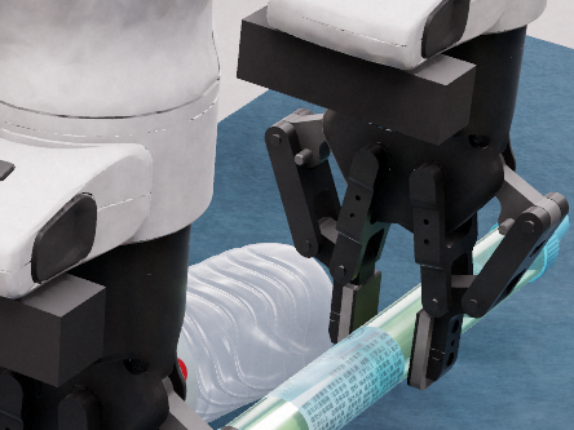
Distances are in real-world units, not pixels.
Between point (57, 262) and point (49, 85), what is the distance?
5.6cm

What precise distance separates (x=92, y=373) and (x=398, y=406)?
386 millimetres

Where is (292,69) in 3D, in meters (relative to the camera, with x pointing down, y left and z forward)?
(-0.056, -0.002, 1.113)

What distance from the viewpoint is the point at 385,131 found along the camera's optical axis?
1.18m

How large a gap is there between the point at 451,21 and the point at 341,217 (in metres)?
0.13

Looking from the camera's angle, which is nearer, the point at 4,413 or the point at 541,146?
the point at 4,413

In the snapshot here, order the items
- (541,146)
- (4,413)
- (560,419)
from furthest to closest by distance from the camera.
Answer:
(541,146), (560,419), (4,413)

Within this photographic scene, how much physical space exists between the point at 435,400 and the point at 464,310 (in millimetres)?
164

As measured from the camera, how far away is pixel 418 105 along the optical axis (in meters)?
1.09

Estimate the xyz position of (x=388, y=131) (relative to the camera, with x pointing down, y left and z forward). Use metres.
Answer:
(-0.034, -0.042, 1.182)

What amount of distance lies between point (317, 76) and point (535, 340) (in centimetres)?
34.3

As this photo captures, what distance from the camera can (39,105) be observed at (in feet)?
2.97

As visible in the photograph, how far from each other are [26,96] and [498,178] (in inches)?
12.21

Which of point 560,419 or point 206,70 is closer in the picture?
point 206,70

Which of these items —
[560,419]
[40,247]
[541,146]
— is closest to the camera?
[40,247]

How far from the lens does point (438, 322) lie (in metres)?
1.21

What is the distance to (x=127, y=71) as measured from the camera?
2.965ft

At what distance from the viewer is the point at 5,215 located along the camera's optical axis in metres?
0.89

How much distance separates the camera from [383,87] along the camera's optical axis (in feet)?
3.59

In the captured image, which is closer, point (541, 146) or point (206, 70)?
point (206, 70)

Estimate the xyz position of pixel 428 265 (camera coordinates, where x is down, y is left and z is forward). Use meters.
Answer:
(0.021, -0.058, 1.189)

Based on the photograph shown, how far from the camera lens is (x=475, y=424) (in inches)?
52.50

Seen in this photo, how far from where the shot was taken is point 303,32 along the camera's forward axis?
109.3 cm
